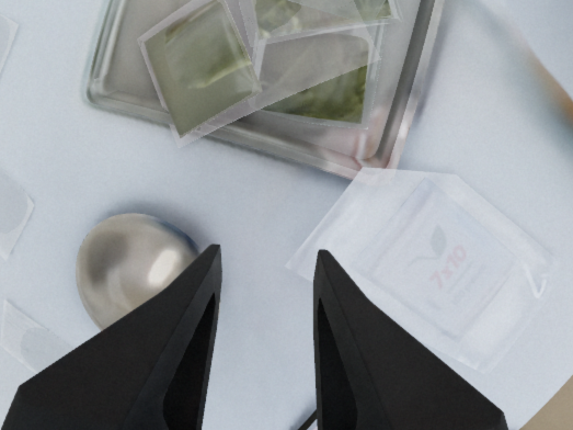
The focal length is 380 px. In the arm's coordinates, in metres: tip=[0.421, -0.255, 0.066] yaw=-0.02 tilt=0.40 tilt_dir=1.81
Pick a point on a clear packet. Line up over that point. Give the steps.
Clear packet: pixel (288, 42)
Where the gripper would land: (289, 205)
Gap right in the image ≈ -0.002 m
Gap up in the image ≈ 0.077 m
Image right, in the arm's axes = (cos(yaw), sin(yaw)) = (cos(-0.02), sin(-0.02)) = (1.000, -0.020)
Image up, in the arm's axes = (-sin(yaw), cos(yaw)) = (0.020, 1.000)
Move = gap right * image right + gap up * image up = -0.002 * (1.000, -0.020) + 0.077 * (0.020, 1.000) = (0.000, 0.077) m
Goal = tip + move = (0.421, -0.255) + (0.000, 0.077) = (0.421, -0.178) m
Length of the move = sqrt(0.000^2 + 0.077^2) = 0.077 m
Lined up to begin with (within 0.02 m)? 0.077 >= 0.02, so no
